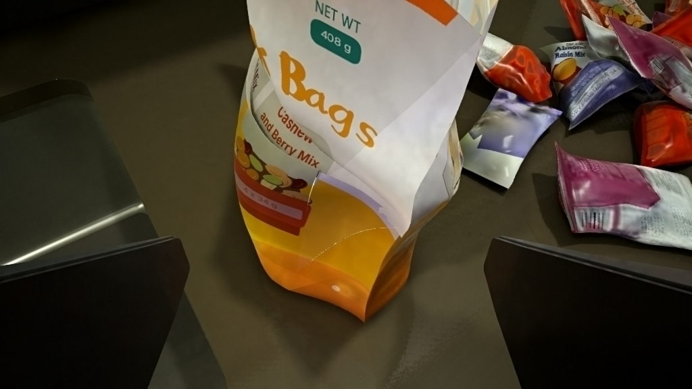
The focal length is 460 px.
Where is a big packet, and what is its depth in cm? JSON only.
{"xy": [359, 159], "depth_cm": 18.7}
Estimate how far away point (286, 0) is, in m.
0.153
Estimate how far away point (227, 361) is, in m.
0.292
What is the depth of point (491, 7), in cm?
12.9
